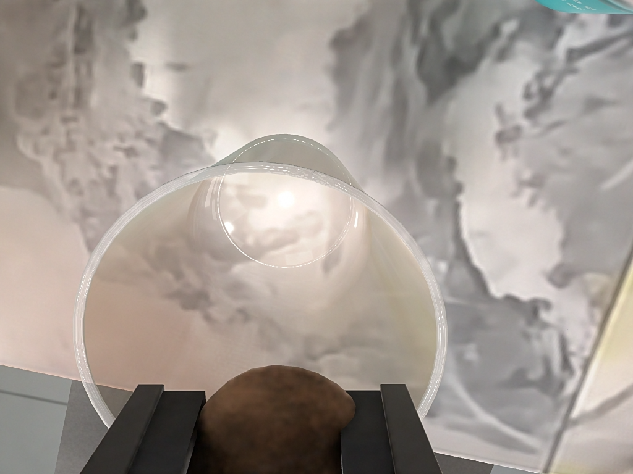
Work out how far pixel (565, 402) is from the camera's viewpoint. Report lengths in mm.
approx. 306 millimetres
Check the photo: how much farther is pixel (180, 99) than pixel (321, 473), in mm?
approx. 161 millimetres
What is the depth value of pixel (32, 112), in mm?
approx. 265 millimetres
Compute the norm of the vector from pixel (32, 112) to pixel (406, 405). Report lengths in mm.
approx. 215 millimetres
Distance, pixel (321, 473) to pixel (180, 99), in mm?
approx. 193 millimetres
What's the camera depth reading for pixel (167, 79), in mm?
approx. 261 millimetres
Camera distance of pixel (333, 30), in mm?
approx. 256 millimetres
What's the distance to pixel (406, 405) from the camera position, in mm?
approx. 112 millimetres
